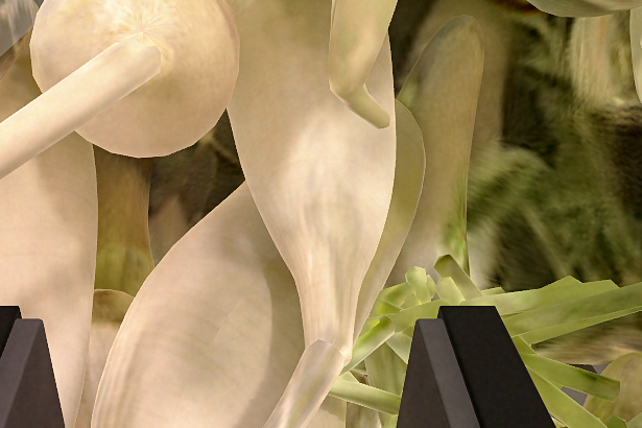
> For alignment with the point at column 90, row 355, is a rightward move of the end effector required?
No
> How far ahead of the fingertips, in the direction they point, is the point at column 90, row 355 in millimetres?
77
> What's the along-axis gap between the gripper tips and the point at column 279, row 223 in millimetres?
63
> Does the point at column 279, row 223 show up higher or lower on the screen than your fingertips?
Higher
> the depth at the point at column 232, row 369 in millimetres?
156
